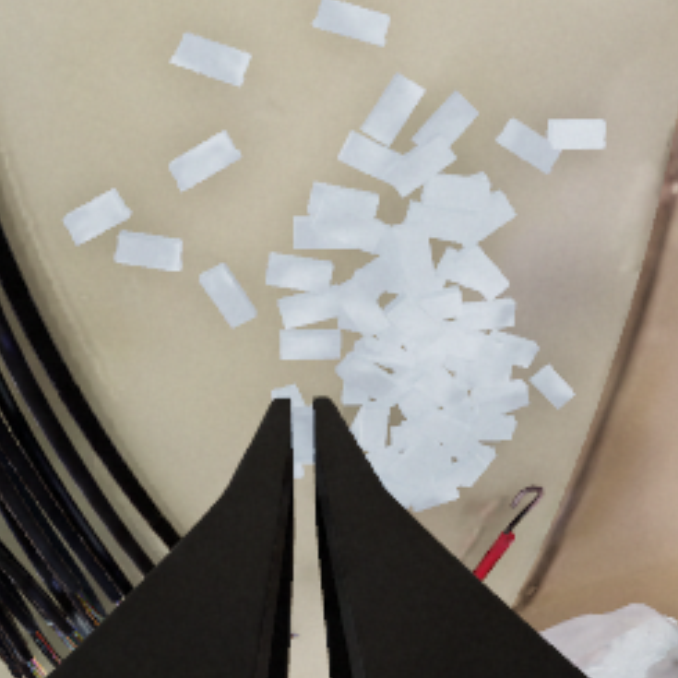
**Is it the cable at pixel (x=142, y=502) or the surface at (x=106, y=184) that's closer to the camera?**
The closer one is the surface at (x=106, y=184).

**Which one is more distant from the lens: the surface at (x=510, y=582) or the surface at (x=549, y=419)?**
Looks like the surface at (x=510, y=582).

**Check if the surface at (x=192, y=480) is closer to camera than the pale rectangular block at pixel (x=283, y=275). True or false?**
False

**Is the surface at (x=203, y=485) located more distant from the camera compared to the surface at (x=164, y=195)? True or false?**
True

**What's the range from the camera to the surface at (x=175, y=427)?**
Somewhere near 15.1 cm.

